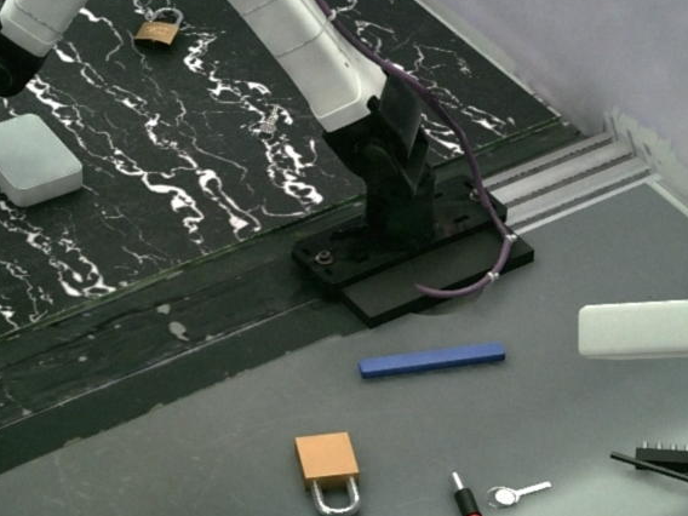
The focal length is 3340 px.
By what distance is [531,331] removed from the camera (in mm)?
2952

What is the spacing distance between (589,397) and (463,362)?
11.4 centimetres

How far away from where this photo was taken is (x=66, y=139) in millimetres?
3158

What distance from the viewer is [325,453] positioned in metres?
2.793

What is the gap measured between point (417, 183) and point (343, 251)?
0.314 ft

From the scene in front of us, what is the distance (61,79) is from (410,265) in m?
0.447

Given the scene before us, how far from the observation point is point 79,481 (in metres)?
2.784

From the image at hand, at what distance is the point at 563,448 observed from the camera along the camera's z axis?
9.285 ft

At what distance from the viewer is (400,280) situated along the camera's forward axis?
9.786 feet

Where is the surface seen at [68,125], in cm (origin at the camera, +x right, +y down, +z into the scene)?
(-26.2, -12.6, 317.7)

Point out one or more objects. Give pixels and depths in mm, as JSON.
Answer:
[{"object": "long curved red rod", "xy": [471, 510], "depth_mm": 2741}, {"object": "blue bar", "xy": [413, 360], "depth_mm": 2901}, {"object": "brass padlock", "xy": [313, 452], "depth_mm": 2794}, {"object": "white rectangular box", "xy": [30, 145], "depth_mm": 3110}]

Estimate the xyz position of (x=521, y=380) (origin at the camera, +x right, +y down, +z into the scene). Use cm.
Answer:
(15.4, 10.7, 289.9)

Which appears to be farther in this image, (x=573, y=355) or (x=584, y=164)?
(x=584, y=164)

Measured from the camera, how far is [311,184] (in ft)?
10.209

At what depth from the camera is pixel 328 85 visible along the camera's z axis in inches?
114.70

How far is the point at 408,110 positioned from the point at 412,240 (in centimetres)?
12.2

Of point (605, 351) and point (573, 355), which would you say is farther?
point (573, 355)
